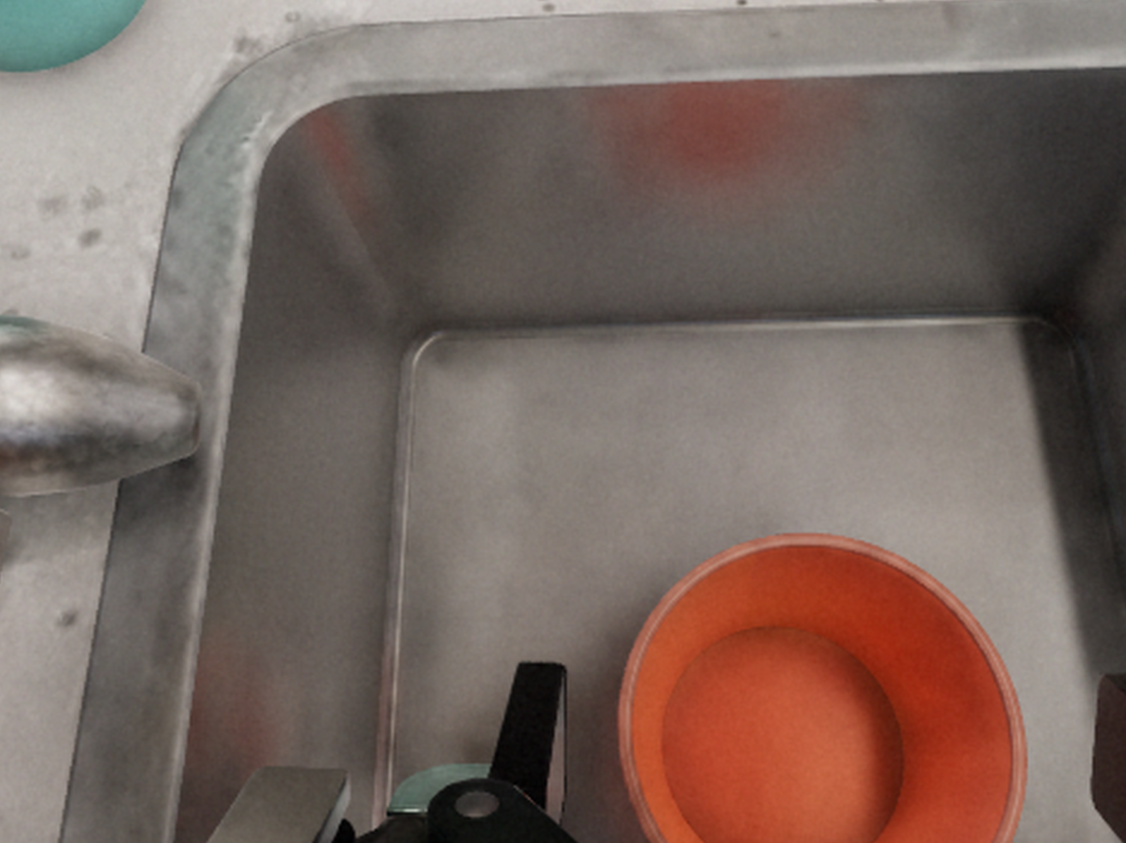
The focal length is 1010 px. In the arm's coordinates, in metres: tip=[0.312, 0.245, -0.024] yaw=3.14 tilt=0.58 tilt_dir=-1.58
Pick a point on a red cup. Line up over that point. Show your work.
Red cup: pixel (855, 839)
Where the gripper would land: (792, 699)
Error right in the image ≈ 0.010 m
Error up in the image ≈ -0.023 m
Image right, in the arm's axes = (cos(yaw), sin(yaw)) = (cos(3.14), sin(3.14)) = (-1.000, 0.002)
Image up, in the arm's axes = (-sin(yaw), cos(yaw)) = (-0.002, -1.000)
Move = error right * image right + error up * image up = 0.010 * (-1.000, 0.002) + (-0.023) * (-0.002, -1.000) = (-0.010, 0.023) m
Goal = tip + move = (0.312, 0.245) + (-0.010, 0.023) = (0.302, 0.268) m
Distance to move = sqrt((-0.010)^2 + 0.023^2) = 0.025 m
Lined up to begin with (within 0.02 m)? 0.025 >= 0.02, so no
